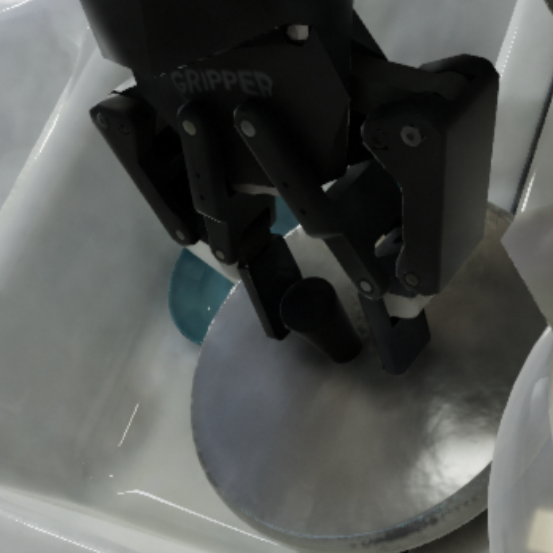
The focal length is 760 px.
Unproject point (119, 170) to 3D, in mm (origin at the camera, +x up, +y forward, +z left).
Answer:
(88, 658, 135)

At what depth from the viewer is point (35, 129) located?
34.56 inches

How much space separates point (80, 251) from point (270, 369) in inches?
14.32

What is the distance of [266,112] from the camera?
0.686 feet

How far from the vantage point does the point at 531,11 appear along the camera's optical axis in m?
0.37

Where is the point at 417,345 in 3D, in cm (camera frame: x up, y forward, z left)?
(-2.4, 26.1, -4.8)

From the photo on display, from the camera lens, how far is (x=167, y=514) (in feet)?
1.78

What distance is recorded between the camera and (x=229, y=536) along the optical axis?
1.655 ft

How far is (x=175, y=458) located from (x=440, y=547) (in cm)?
35.8

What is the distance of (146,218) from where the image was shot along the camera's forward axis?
673 millimetres

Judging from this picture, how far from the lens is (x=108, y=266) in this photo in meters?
0.64

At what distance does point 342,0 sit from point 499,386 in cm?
13.1

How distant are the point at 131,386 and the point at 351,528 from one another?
41.5 centimetres

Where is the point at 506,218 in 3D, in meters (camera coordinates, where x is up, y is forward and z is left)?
(0.020, 0.289, -0.084)

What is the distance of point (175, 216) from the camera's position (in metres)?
0.28

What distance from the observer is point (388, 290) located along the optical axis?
0.23m
